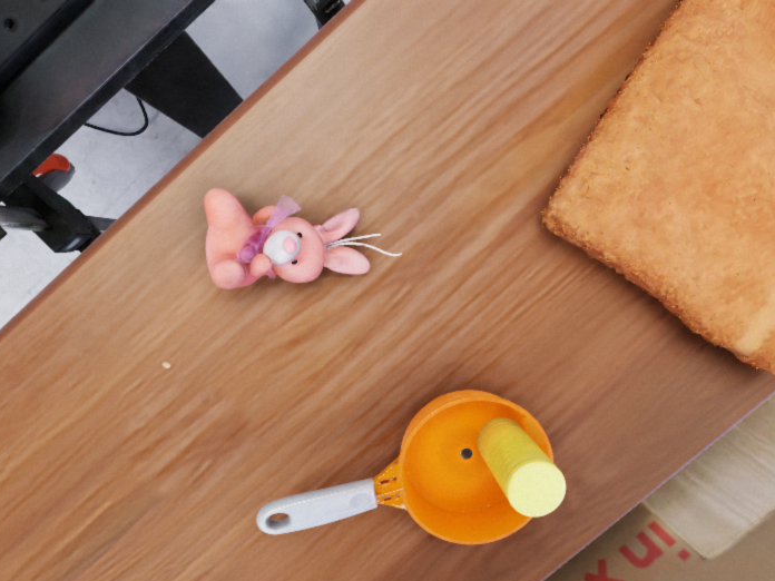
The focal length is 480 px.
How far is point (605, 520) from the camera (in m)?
0.312
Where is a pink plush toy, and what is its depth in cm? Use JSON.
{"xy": [270, 253], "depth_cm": 23.8}
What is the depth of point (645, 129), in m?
0.248
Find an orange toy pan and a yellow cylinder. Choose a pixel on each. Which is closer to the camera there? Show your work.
Orange toy pan: pixel (415, 482), depth ≈ 29.4 cm
Yellow cylinder: pixel (541, 496), depth ≈ 23.4 cm
Comparison: 23.4 < 29.4
Answer: yellow cylinder
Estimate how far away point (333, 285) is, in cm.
27.7
